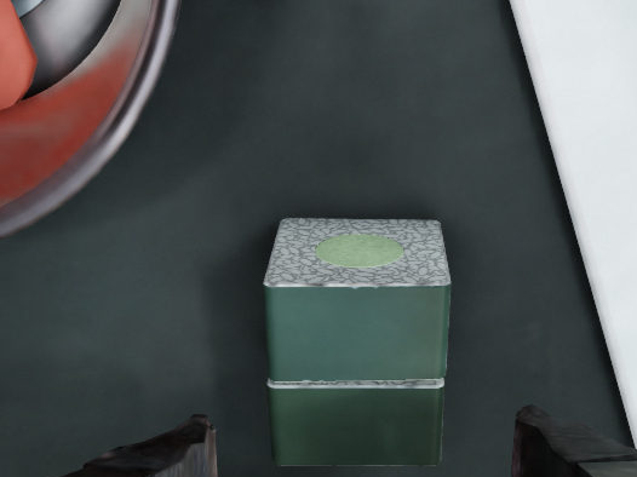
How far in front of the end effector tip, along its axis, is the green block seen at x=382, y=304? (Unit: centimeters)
Roughly 1.7 centimetres
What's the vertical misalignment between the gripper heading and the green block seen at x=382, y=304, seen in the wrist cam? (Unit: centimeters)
1.8 centimetres up
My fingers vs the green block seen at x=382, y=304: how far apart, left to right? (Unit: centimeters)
0.3 centimetres to the right
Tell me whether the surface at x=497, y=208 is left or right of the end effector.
Right
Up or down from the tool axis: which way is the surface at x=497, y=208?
Up
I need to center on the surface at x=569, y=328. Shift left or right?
Right
